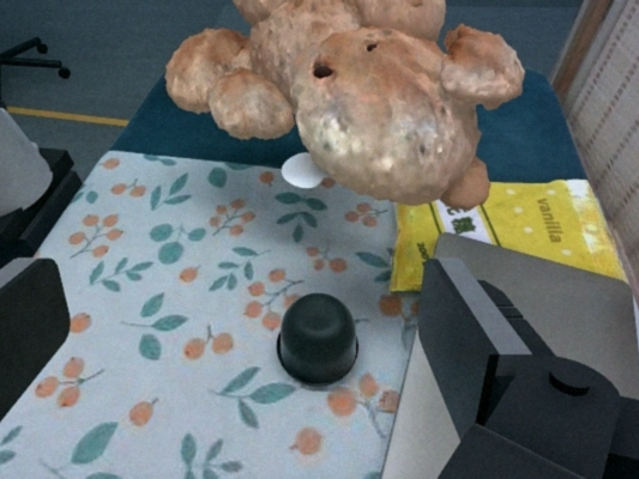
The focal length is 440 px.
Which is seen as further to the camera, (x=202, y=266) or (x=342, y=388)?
(x=202, y=266)

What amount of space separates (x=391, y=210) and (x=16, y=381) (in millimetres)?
546

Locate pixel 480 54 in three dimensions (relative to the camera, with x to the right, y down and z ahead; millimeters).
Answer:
(111, -128, 313)

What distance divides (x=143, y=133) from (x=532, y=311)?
620 millimetres

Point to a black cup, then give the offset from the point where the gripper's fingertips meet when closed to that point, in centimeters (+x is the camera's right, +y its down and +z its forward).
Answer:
[320, 325], offset (2.0, 6.8, 29.7)

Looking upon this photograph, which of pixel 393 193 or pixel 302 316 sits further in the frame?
pixel 302 316

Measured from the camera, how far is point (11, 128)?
559 millimetres

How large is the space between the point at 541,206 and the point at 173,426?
49.5 centimetres

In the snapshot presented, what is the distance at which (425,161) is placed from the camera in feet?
1.021

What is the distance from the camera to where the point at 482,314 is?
0.259 ft

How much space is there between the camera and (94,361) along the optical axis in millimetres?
460

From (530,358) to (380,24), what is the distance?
38.3 cm

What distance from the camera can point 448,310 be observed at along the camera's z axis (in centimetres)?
8.7

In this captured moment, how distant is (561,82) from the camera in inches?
33.92

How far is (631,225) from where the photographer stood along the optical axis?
0.689m

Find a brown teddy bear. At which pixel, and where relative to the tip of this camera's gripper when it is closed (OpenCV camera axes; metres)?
(341, 58), offset (0.035, -0.149, 0.230)

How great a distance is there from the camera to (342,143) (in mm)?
333

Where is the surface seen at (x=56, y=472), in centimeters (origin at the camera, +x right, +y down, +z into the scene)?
(-23.6, 21.0, 39.0)

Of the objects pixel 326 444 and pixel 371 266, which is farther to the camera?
pixel 371 266
